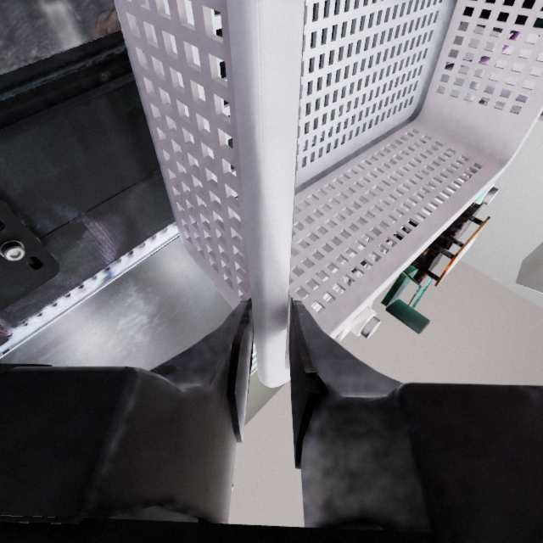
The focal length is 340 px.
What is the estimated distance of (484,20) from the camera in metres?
0.289

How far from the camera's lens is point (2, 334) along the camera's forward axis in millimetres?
236

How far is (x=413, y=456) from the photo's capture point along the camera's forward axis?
0.028m

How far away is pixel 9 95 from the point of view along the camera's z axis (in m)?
0.175

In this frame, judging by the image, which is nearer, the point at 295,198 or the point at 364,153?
the point at 295,198

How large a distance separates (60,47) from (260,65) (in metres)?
0.163

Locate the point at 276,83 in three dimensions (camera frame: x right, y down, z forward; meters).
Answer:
(0.001, -0.038, 0.069)

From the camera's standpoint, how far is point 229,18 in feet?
0.200

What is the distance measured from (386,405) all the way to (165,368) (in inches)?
2.10

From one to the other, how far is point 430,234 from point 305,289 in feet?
0.382

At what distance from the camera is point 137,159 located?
23.3 cm

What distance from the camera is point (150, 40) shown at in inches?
4.74

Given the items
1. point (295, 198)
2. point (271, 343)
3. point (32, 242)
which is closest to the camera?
point (271, 343)

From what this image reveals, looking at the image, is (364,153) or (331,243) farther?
(364,153)

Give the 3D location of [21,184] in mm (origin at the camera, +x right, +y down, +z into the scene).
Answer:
(-140, -49, 191)

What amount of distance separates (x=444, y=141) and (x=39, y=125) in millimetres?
344

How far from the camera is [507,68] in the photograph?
0.297 metres
